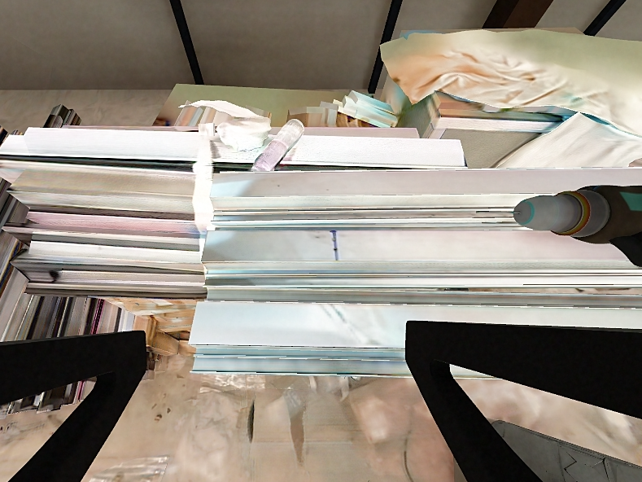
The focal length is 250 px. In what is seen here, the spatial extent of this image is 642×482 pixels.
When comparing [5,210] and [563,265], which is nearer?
[563,265]

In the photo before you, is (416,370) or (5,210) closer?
(416,370)

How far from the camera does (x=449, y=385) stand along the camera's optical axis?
74 mm

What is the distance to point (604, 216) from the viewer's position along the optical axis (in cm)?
29.1

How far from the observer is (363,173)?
324mm

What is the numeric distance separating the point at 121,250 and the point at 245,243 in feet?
1.21

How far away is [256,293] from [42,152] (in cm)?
57.1

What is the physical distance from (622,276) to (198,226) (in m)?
0.61

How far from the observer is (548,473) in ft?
2.63

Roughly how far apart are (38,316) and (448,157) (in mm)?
1192

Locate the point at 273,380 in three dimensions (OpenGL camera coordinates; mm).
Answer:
(-209, -562, -997)

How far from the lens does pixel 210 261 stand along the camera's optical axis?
0.26 meters

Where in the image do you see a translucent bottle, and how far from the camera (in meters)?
(266,157), 0.429 meters

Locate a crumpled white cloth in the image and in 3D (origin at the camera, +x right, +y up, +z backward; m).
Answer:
[233,133], at (-0.177, 0.210, -0.454)

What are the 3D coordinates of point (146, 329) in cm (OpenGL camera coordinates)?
(-59.8, -29.5, -75.9)

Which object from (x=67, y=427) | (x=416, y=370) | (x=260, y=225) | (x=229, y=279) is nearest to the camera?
(x=67, y=427)

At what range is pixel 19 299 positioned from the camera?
61.0 cm

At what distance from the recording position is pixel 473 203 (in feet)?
1.12

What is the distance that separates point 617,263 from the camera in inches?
13.07
